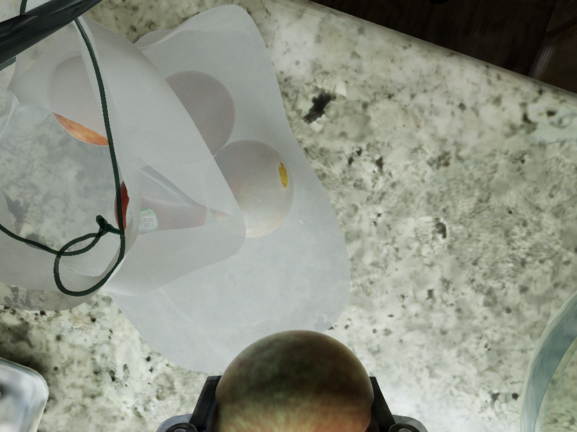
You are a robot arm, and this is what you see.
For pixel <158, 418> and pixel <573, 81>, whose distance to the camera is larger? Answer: pixel <573, 81>
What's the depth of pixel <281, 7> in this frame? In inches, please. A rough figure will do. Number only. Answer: 11
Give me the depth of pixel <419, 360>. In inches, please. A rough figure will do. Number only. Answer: 12
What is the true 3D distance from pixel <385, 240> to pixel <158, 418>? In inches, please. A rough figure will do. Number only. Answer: 11
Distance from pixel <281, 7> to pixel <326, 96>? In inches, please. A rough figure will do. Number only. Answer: 3
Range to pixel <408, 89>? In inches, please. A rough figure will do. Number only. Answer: 11
